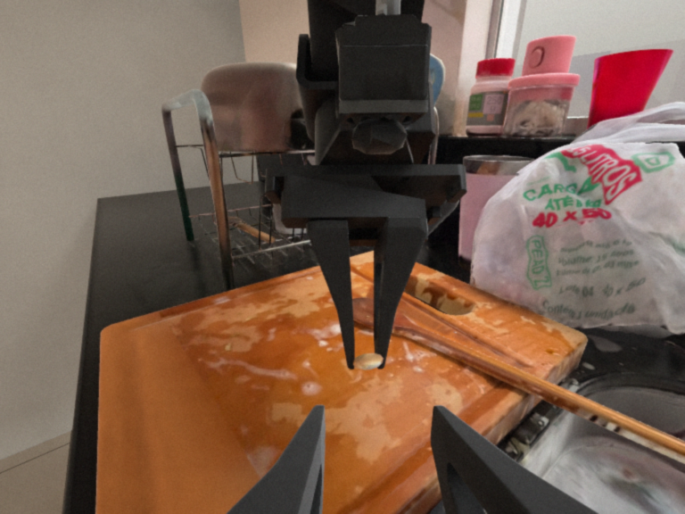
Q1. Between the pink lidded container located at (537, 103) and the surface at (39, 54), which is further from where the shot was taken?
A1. The surface at (39, 54) is the farther one.

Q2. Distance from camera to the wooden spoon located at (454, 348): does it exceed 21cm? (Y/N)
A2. Y

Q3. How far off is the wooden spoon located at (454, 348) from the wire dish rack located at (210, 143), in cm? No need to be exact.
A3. 33cm

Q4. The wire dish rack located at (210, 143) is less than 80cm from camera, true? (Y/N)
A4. Y

